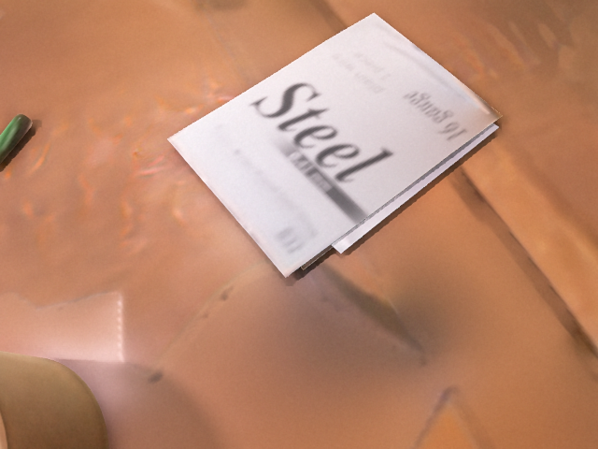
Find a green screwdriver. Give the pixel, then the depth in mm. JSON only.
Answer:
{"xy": [11, 129], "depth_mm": 238}

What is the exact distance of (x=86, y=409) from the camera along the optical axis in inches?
6.78

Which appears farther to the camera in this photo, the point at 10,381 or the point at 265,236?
the point at 265,236

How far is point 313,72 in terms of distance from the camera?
0.793 feet

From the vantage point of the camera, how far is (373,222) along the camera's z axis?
204 millimetres

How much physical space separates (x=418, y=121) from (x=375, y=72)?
4.1 centimetres

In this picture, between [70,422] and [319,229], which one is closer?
[70,422]

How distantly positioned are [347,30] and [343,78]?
0.037 meters

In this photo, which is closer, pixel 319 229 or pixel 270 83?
pixel 319 229

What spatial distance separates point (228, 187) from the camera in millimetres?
216

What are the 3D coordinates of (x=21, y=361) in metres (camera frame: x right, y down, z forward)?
(-0.107, 0.053, 0.161)

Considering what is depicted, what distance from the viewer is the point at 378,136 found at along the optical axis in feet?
0.725

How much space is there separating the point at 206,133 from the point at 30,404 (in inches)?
5.84

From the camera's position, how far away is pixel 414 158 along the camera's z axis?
0.701 feet

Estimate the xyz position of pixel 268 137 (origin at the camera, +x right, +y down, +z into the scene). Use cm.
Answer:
(-1.7, -4.7, 22.7)

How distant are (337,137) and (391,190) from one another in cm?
4.2

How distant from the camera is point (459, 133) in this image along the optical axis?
218 mm

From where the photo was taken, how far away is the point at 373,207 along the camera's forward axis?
0.205 meters

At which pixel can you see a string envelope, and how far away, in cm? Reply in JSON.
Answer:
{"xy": [359, 84], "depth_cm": 23.5}
